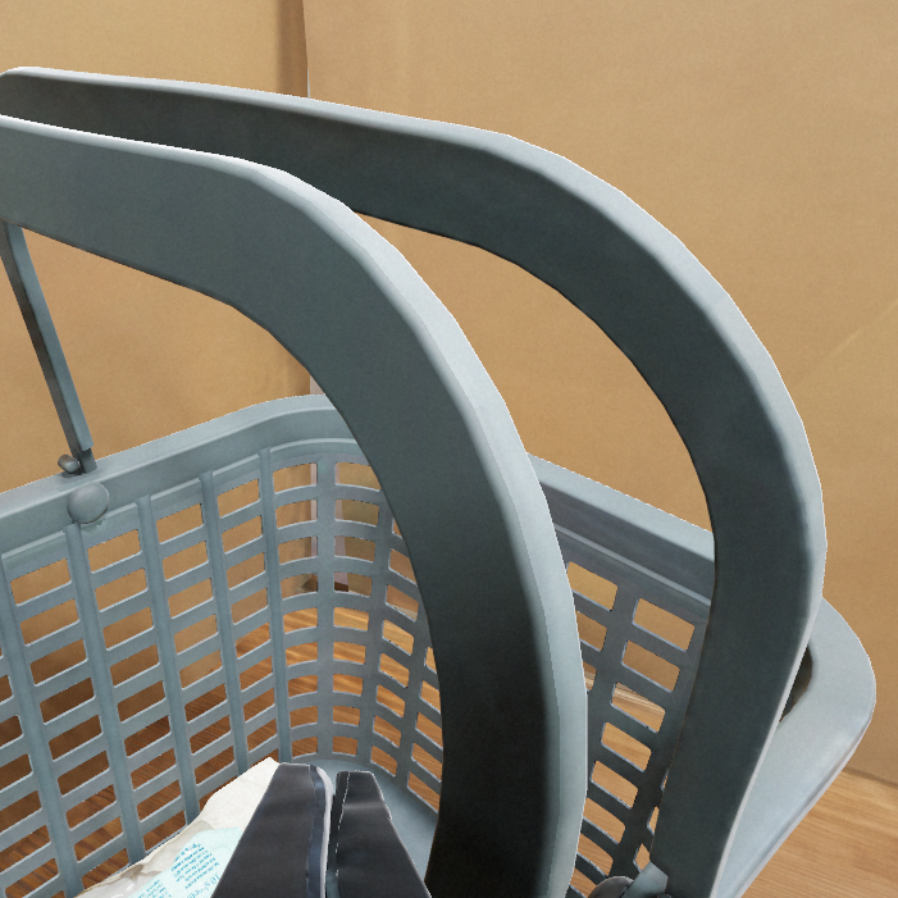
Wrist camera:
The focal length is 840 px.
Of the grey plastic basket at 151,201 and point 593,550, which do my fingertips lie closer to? The grey plastic basket.
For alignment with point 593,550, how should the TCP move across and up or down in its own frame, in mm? Right: 118 mm, down: 109 mm.
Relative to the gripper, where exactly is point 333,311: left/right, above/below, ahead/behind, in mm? Right: 2 mm, up: 50 mm, forward: 26 mm.
